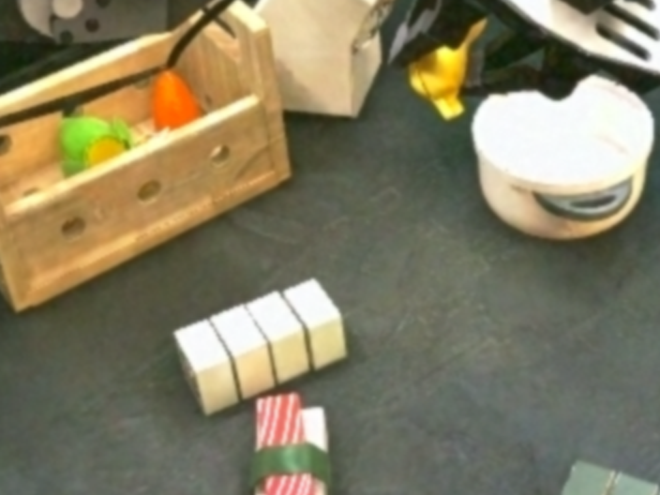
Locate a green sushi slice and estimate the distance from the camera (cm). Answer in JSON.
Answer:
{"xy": [626, 493], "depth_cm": 71.2}

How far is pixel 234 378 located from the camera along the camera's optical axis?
32.74 inches

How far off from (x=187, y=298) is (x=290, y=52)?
19.6 cm

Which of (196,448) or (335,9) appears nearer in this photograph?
(196,448)

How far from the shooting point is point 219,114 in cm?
91.8

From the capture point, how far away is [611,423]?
79.3cm

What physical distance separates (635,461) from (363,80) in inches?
14.42

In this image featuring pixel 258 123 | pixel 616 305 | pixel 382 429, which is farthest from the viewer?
pixel 258 123

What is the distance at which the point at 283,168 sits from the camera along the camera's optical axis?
38.00 inches

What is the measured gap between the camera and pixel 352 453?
2.614 ft

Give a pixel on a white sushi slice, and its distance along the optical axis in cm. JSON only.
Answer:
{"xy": [283, 326], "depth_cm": 82.1}

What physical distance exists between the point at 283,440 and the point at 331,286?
15.5 cm

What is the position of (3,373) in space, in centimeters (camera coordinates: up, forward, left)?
(-7.5, 86.9, 19.3)

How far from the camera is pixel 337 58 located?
38.48 inches

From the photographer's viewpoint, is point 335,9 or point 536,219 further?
point 335,9

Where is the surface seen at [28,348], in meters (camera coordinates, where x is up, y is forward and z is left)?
(-0.061, 0.882, 0.181)

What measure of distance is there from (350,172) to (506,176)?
0.453 ft

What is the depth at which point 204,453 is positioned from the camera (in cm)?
80.8

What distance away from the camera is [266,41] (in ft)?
2.932
